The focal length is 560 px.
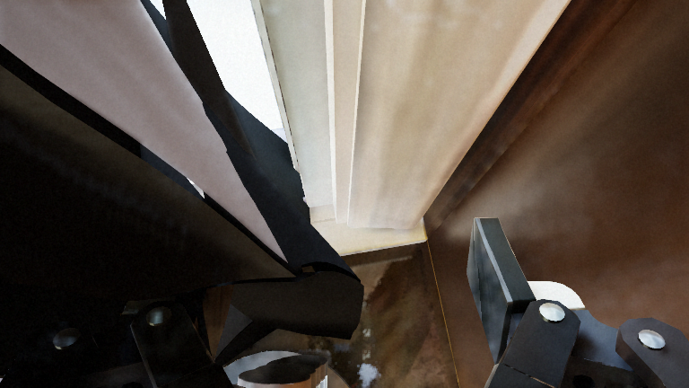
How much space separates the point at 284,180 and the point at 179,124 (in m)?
0.429

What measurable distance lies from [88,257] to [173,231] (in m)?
0.013

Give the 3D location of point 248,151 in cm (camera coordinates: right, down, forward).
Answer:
(-3.9, -1.8, 22.9)

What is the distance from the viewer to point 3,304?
0.353m

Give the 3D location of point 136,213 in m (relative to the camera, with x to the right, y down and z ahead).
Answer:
(-0.023, 0.002, 0.063)

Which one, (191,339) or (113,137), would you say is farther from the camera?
(191,339)

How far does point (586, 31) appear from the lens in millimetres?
213

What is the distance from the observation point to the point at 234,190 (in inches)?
3.33

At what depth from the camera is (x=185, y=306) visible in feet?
0.425

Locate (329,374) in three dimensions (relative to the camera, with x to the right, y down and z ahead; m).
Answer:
(-0.016, 0.190, 0.588)

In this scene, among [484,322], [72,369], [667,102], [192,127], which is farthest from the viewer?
[667,102]

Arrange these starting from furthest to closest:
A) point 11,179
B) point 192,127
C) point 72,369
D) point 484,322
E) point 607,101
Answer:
point 607,101 → point 484,322 → point 72,369 → point 192,127 → point 11,179

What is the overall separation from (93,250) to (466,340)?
1.691 feet

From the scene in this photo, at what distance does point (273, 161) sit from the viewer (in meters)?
0.475

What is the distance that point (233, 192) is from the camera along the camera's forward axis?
83mm

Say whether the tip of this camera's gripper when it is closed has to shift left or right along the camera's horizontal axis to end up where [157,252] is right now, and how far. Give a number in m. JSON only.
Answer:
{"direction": "left", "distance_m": 0.028}

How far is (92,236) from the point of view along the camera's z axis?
6.7 centimetres

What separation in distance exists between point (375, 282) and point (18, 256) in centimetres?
58.8

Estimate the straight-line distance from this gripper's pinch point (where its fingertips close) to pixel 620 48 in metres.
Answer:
0.122

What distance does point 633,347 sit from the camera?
4.49 inches

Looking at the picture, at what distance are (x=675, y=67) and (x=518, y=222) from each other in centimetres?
17.4

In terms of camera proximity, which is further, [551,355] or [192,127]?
[551,355]

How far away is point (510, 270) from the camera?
139 mm

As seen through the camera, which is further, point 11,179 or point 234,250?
point 234,250

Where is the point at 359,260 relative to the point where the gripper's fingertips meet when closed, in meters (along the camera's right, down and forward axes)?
(0.015, 0.067, 0.476)

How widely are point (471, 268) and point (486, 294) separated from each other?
0.048ft

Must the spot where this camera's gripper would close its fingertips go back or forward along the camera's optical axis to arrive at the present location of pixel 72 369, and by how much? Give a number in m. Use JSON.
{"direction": "back", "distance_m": 0.061}
